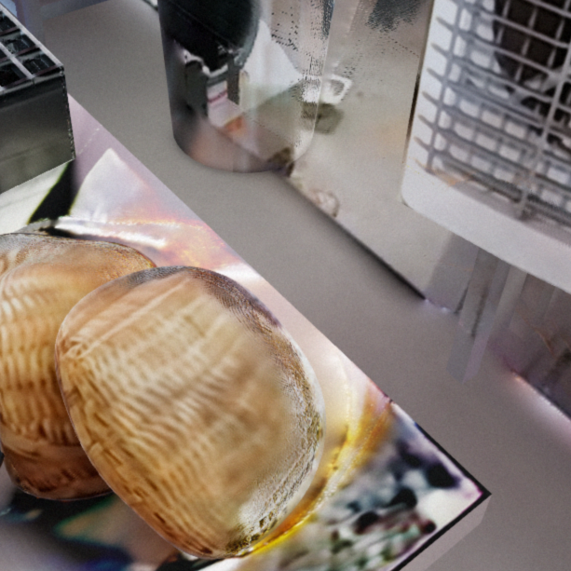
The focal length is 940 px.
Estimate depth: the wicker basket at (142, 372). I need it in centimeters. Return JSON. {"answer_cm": 52.4}
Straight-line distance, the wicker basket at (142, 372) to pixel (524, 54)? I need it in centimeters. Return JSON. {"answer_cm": 69.5}
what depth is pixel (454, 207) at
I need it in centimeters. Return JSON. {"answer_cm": 124.0}
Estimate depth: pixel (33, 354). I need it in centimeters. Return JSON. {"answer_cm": 55.5}
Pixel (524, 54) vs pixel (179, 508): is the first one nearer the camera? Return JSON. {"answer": false}
